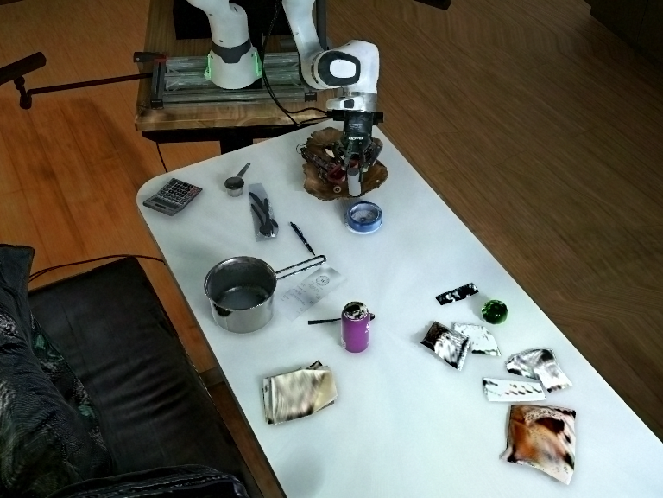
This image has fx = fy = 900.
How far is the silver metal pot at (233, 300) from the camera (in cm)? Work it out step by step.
Physical span ≈ 15.2 cm
Edge pixels: (265, 262), (266, 325)
Apparent span = √((266 - 265)² + (325 - 262)²) = 63 px
Depth = focal length · physical span / apparent span = 900 · 15.2 / 63 = 217.1 cm
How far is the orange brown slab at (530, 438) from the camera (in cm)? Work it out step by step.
Physical span ≈ 14.1 cm
Edge pixels: (507, 434), (574, 448)
Apparent span = √((574 - 507)² + (448 - 434)²) = 68 px
Depth = focal length · physical span / apparent span = 900 · 14.1 / 68 = 186.6 cm
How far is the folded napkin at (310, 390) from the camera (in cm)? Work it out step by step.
Physical span ≈ 14.5 cm
Edge pixels: (271, 401), (334, 385)
Apparent span = √((334 - 271)² + (401 - 385)²) = 65 px
Depth = focal length · physical span / apparent span = 900 · 14.5 / 65 = 200.8 cm
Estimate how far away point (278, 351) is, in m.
2.116
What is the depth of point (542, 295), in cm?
319.7
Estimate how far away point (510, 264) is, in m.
3.304
